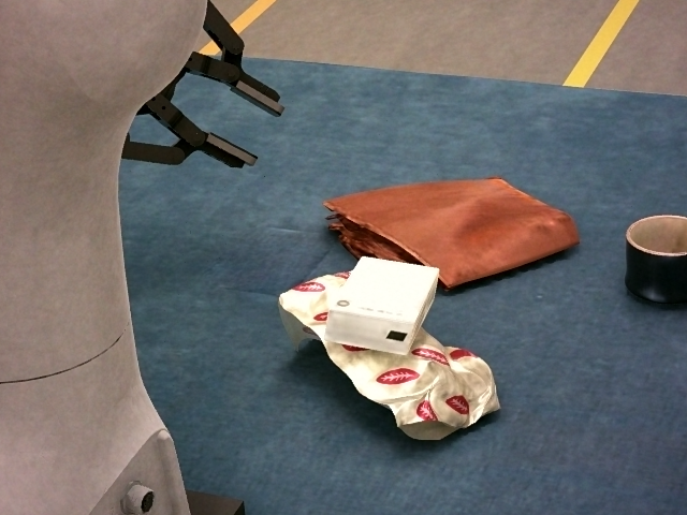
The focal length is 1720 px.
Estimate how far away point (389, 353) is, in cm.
103.7
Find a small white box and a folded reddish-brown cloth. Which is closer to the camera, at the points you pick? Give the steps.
Small white box: pixel (400, 299), depth: about 103.9 cm
Folded reddish-brown cloth: pixel (517, 223), depth: about 120.5 cm
Comparison: 103.9 < 120.5
Answer: small white box
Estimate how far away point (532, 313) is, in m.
1.146
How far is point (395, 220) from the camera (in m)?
1.211
